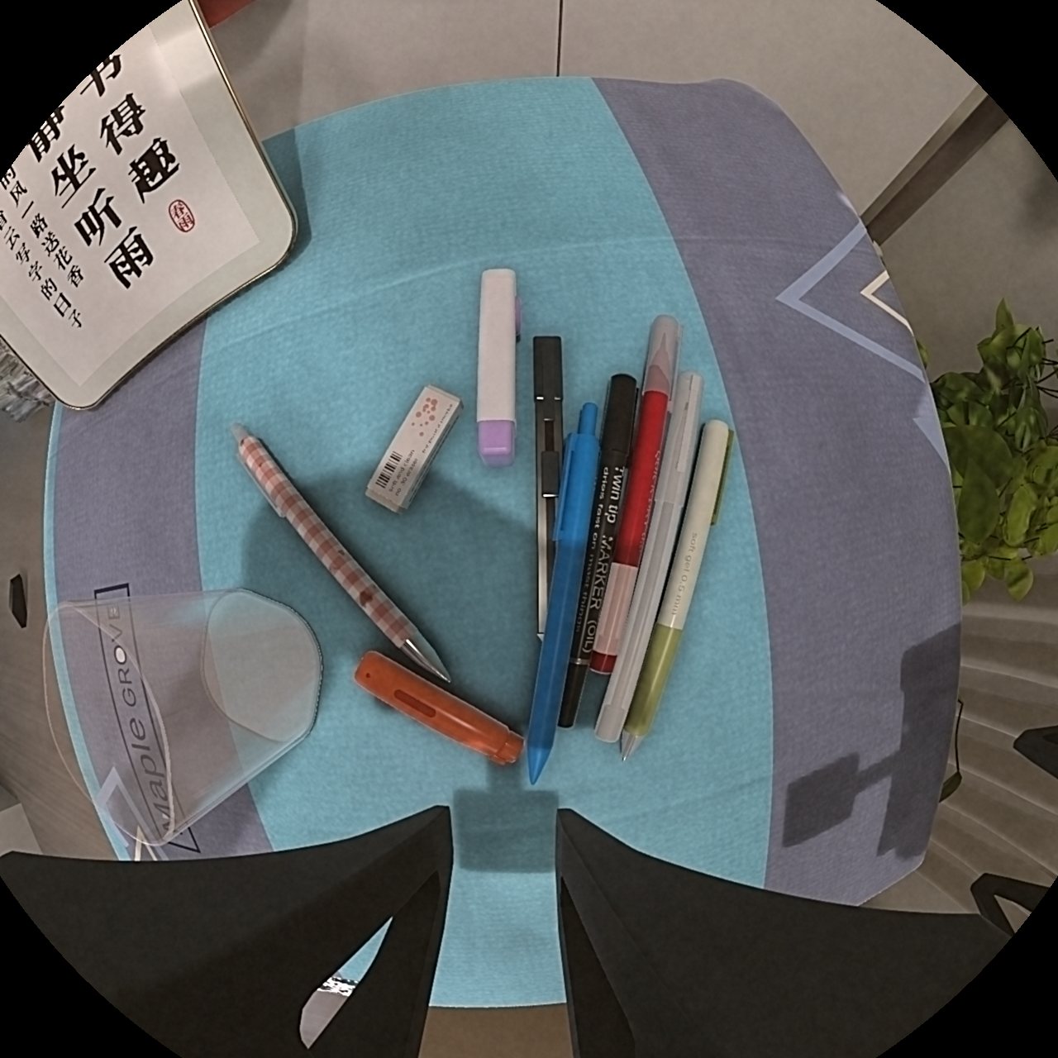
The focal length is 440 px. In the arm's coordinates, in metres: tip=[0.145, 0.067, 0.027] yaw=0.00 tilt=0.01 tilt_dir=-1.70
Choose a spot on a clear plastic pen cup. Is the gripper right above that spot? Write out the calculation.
Clear plastic pen cup: at (180, 708)
Spot straight below the gripper: (516, 695)
Gap right in the picture ~ -0.083 m
Gap up in the picture ~ 0.016 m, after correcting for the viewing angle (in raw pixels, the point is below the landing spot)
Picture right, in the arm's axes = (cos(yaw), sin(yaw)) = (cos(0.00), sin(0.00)) = (1.000, 0.000)
Picture up, in the arm's axes = (-sin(yaw), cos(yaw)) = (0.000, 1.000)
Move = gap right * picture right + gap up * picture up = -0.083 * (1.000, 0.000) + 0.016 * (0.000, 1.000) = (-0.083, 0.016) m
Goal = tip + move = (0.145, 0.067) + (-0.083, 0.016) = (0.062, 0.083) m
Length of the move = sqrt((-0.083)**2 + 0.016**2) = 0.085 m
Lined up (within 0.02 m)? 0.085 >= 0.02, so no
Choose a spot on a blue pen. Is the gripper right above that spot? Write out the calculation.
Blue pen: at (559, 618)
Spot straight below the gripper: (516, 695)
Gap right in the picture ~ 0.016 m
Gap up in the picture ~ 0.034 m
Picture right, in the arm's axes = (cos(yaw), sin(yaw)) = (cos(0.00), sin(0.00)) = (1.000, 0.000)
Picture up, in the arm's axes = (-sin(yaw), cos(yaw)) = (0.000, 1.000)
Move = gap right * picture right + gap up * picture up = 0.016 * (1.000, 0.000) + 0.034 * (0.000, 1.000) = (0.016, 0.034) m
Goal = tip + move = (0.145, 0.067) + (0.016, 0.034) = (0.161, 0.101) m
Length of the move = sqrt(0.016**2 + 0.034**2) = 0.038 m
Lined up (within 0.02 m)? 0.038 >= 0.02, so no
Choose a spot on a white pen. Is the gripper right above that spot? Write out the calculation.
White pen: at (662, 550)
Spot straight below the gripper: (516, 695)
Gap right in the picture ~ 0.055 m
Gap up in the picture ~ 0.058 m
Picture right, in the arm's axes = (cos(yaw), sin(yaw)) = (cos(0.00), sin(0.00)) = (1.000, 0.000)
Picture up, in the arm's axes = (-sin(yaw), cos(yaw)) = (0.000, 1.000)
Move = gap right * picture right + gap up * picture up = 0.055 * (1.000, 0.000) + 0.058 * (0.000, 1.000) = (0.055, 0.058) m
Goal = tip + move = (0.145, 0.067) + (0.055, 0.058) = (0.200, 0.125) m
Length of the move = sqrt(0.055**2 + 0.058**2) = 0.080 m
Lined up (within 0.02 m)? 0.080 >= 0.02, so no
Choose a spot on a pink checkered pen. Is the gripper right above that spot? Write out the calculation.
Pink checkered pen: at (342, 567)
Spot straight below the gripper: (516, 695)
Gap right in the picture ~ -0.067 m
Gap up in the picture ~ 0.052 m
Picture right, in the arm's axes = (cos(yaw), sin(yaw)) = (cos(0.00), sin(0.00)) = (1.000, 0.000)
Picture up, in the arm's axes = (-sin(yaw), cos(yaw)) = (0.000, 1.000)
Move = gap right * picture right + gap up * picture up = -0.067 * (1.000, 0.000) + 0.052 * (0.000, 1.000) = (-0.067, 0.052) m
Goal = tip + move = (0.145, 0.067) + (-0.067, 0.052) = (0.078, 0.119) m
Length of the move = sqrt((-0.067)**2 + 0.052**2) = 0.085 m
Lined up (within 0.02 m)? 0.085 >= 0.02, so no
